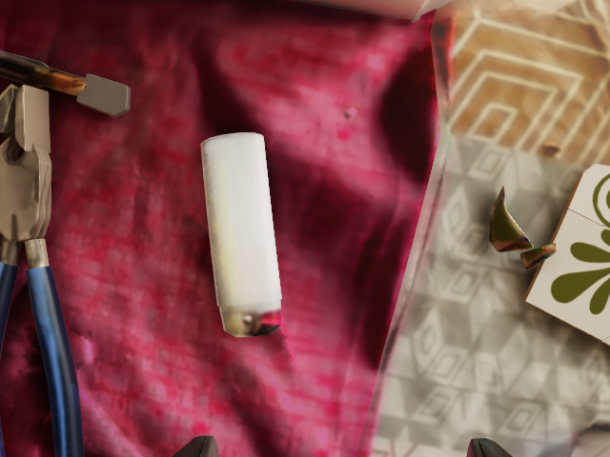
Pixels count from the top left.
Input: What is the depth value of the white cylinder at (x=245, y=231)?
Output: about 220 mm
Input: Let me know the depth of the blue handled running pliers at (x=17, y=121).
Output: about 216 mm
Input: Along the viewing direction, how far away is the surface at (x=19, y=129)?
Output: about 216 mm
Input: The surface at (x=14, y=188) is how far from the camera?
Output: about 222 mm
Input: How far is the surface at (x=542, y=291) from me, looking through this camera?
Output: about 219 mm
